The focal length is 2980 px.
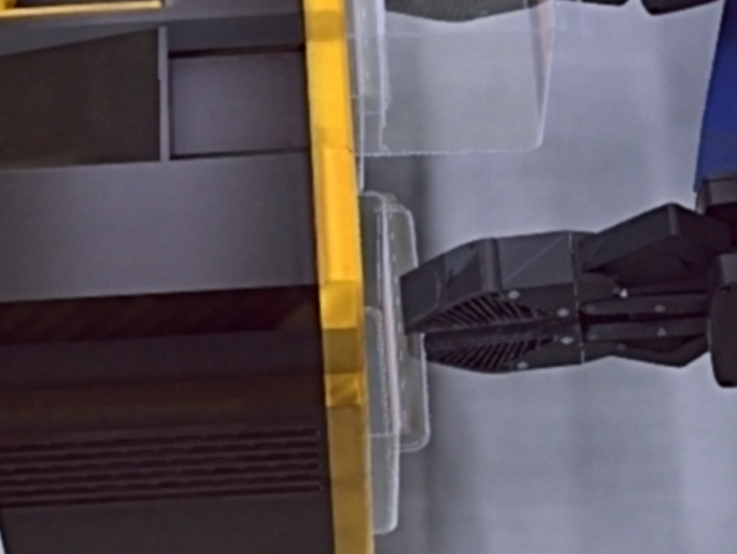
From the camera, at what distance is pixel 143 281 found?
1.064 meters

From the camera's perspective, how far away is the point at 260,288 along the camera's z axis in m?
1.062

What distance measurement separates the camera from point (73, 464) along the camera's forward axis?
3.651ft

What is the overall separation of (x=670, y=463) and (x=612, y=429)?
0.032 m

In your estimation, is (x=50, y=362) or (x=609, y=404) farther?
(x=609, y=404)

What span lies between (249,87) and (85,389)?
0.133 meters

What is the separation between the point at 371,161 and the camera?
4.890 ft

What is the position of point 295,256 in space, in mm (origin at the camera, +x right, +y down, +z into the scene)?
(-26, -7, 1068)

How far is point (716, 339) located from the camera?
46.42 inches

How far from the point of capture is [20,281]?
3.493ft

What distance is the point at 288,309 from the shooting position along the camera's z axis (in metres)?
1.064

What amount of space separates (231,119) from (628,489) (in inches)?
13.68

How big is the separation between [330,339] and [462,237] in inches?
15.68

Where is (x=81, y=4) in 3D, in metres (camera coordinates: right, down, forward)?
(-0.111, -0.106, 1.155)

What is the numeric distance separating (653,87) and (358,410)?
467 mm

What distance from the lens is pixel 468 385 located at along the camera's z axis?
1.413 m

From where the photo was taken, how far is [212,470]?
1.126m

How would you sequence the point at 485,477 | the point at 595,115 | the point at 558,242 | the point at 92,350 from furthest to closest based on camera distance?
the point at 595,115
the point at 485,477
the point at 558,242
the point at 92,350

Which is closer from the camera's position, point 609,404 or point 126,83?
point 126,83

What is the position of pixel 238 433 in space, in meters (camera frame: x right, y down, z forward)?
(-0.048, 0.058, 1.101)

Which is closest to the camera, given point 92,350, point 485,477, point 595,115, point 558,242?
point 92,350

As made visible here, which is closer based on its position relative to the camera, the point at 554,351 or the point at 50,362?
the point at 50,362

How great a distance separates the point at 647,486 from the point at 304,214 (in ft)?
1.174
